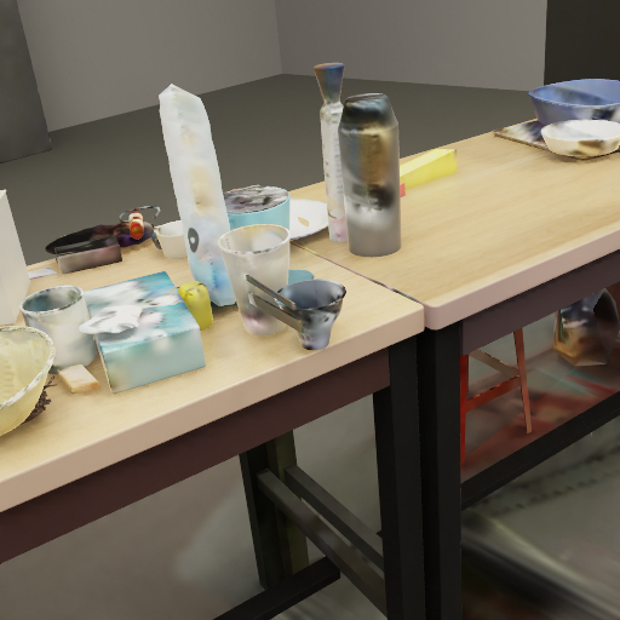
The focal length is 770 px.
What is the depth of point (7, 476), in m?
0.797
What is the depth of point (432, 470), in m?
1.195
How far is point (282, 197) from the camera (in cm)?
115.5
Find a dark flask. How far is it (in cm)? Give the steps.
Position in the image: (367, 190)
Edges: (366, 93), (374, 256)
Span in the image = √((374 − 366)² + (256 − 93)²) = 163 px
True span ≈ 24.9 cm
Depth = focal length × true span / span in the image = 770 × 24.9 / 163 = 117.6 cm
